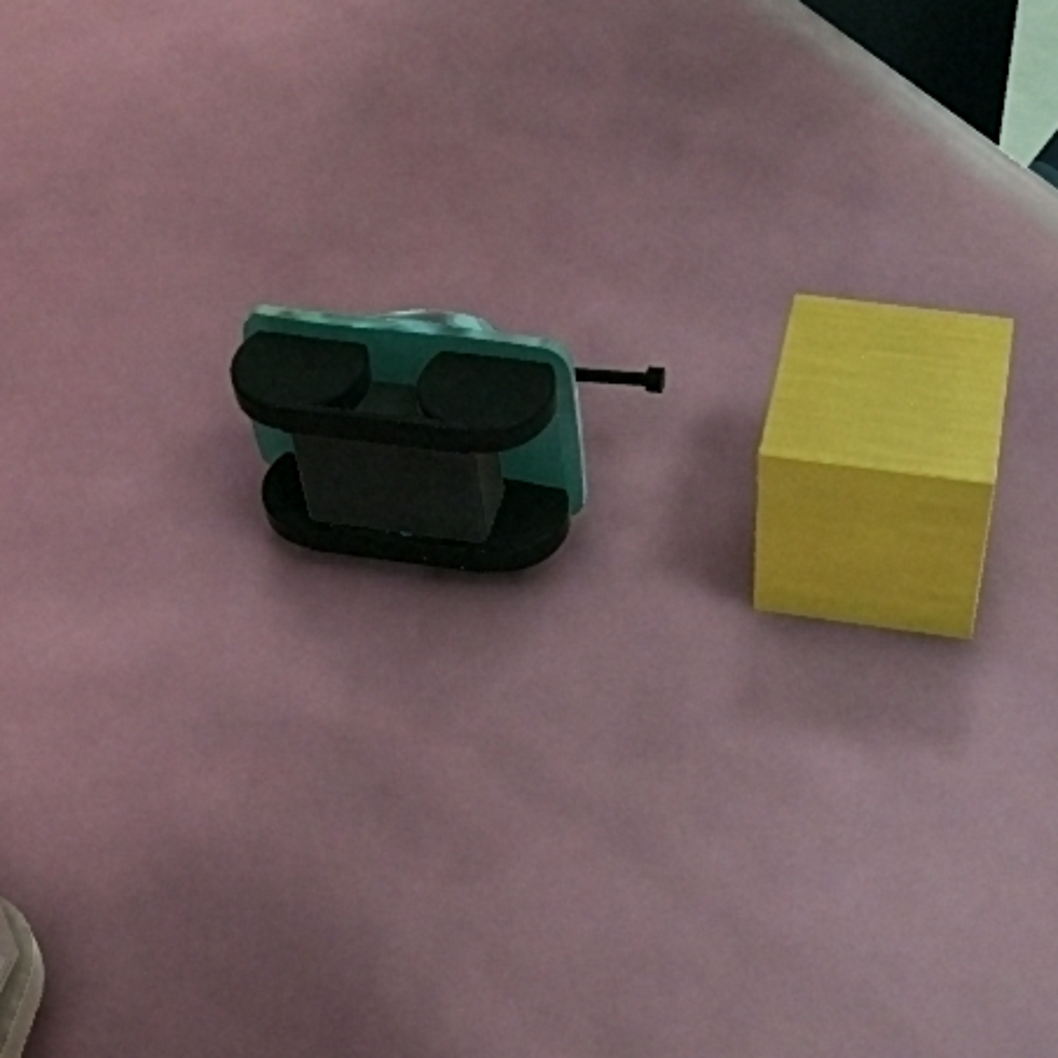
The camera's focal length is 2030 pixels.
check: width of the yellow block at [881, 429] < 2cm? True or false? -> false
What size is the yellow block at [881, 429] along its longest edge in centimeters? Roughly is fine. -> 5
